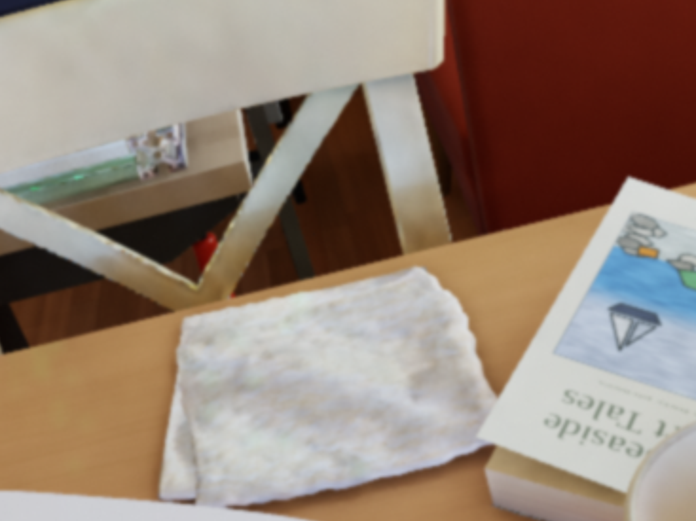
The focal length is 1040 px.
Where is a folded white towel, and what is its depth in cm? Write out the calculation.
Pixel: (294, 366)
Endpoints: (168, 423), (477, 356)
Span in pixels = sqrt((477 - 168)**2 + (423 - 356)**2) = 316 px
Physical span ~ 16.5 cm
Depth = focal length * physical span / span in pixels = 1040 * 16.5 / 316 = 54.3 cm
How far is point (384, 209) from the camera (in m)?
2.10
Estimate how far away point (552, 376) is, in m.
0.46
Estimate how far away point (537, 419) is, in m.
0.44
